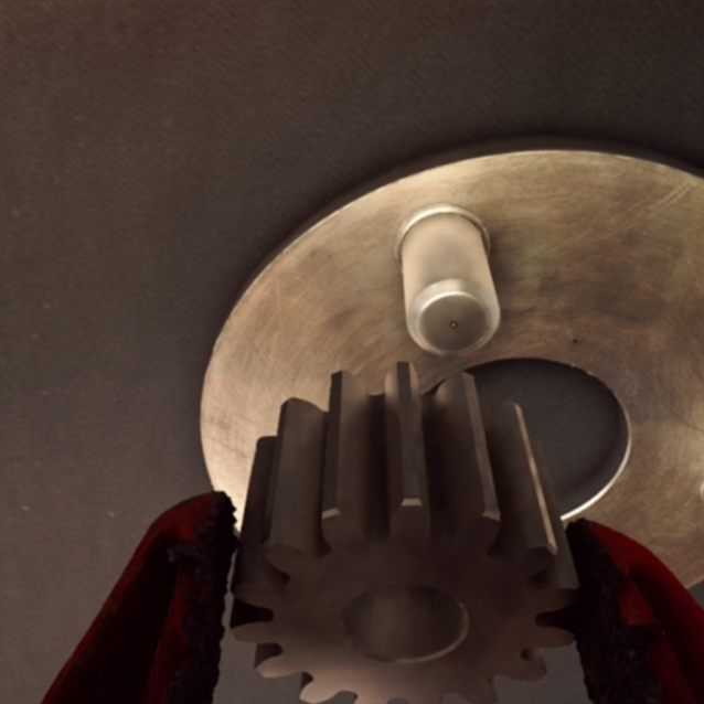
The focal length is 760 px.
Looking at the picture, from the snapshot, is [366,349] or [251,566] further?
[366,349]

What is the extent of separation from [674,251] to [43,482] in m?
0.153

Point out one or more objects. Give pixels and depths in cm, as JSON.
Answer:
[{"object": "silver gear", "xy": [418, 608], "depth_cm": 10.1}]

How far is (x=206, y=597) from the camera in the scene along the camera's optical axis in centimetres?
7.4

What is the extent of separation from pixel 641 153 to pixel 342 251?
5.5 cm

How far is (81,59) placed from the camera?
5.08 inches

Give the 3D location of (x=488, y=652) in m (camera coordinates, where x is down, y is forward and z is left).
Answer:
(0.037, 0.094, -0.017)

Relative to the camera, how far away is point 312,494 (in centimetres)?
9.1

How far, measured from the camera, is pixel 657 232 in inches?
5.37

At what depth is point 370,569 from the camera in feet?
0.280

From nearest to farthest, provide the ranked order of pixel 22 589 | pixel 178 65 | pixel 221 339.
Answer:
pixel 178 65 < pixel 221 339 < pixel 22 589

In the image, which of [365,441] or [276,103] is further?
[276,103]

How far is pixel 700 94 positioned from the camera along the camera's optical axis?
0.427 feet

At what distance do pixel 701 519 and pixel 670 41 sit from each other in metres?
0.109

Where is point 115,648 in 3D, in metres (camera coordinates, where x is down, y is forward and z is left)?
(0.029, 0.074, 0.023)

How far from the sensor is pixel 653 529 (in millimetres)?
181

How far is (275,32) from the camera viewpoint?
126 millimetres

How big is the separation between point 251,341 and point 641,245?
76mm
